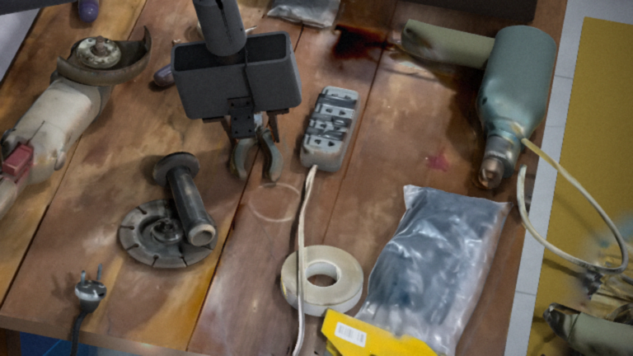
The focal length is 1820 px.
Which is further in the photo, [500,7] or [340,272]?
[500,7]

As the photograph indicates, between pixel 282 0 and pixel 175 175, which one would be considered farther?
pixel 282 0

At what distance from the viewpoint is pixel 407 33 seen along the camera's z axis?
2.318 m

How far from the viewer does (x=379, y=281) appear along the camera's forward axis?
2015 mm

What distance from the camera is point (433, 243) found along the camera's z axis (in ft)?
6.744

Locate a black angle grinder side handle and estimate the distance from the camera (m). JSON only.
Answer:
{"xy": [182, 188], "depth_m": 2.079}

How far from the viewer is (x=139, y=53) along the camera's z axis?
87.11 inches

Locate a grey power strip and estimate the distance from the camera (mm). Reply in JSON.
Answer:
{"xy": [322, 136], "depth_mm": 2174}

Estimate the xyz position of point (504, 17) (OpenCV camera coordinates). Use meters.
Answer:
(0.249, -0.212, 2.407)

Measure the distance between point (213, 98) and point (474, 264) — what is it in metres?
0.354

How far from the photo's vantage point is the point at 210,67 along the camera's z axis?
6.734ft

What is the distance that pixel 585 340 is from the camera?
6.668 ft

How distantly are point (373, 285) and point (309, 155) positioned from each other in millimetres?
220

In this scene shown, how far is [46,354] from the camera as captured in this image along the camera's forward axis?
2587mm

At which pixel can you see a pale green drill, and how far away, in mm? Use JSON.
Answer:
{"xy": [515, 113], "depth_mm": 2183}

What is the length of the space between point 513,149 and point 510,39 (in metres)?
0.185

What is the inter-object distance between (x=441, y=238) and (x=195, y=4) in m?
0.385

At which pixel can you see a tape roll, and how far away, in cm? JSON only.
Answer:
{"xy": [353, 285], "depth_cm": 200.9}

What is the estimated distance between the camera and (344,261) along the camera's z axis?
203.5 cm

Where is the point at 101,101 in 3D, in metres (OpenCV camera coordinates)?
(-0.258, -0.092, 2.183)

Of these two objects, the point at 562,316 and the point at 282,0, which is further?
the point at 282,0

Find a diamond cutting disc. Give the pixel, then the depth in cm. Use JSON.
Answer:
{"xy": [164, 244], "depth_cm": 205.5}
